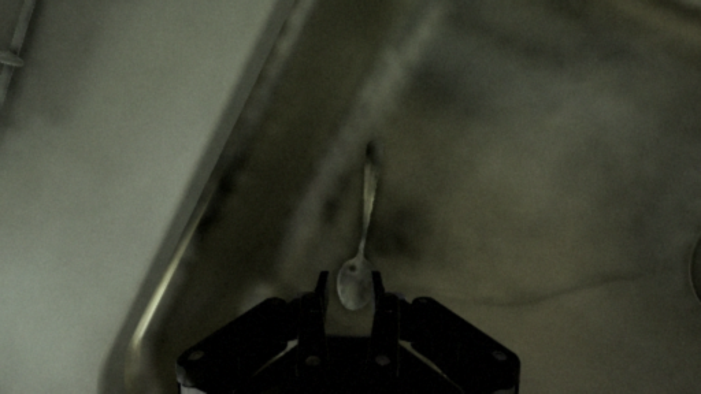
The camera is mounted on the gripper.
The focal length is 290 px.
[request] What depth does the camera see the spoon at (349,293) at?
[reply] around 0.27 m
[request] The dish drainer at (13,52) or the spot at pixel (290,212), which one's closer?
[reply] the dish drainer at (13,52)
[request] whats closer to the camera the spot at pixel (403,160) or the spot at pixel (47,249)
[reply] the spot at pixel (47,249)
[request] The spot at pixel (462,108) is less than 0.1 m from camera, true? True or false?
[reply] false
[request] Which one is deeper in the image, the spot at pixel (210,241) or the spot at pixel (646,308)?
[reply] the spot at pixel (646,308)
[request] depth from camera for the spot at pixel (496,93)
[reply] around 0.24 m
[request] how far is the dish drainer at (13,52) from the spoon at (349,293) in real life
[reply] around 0.26 m
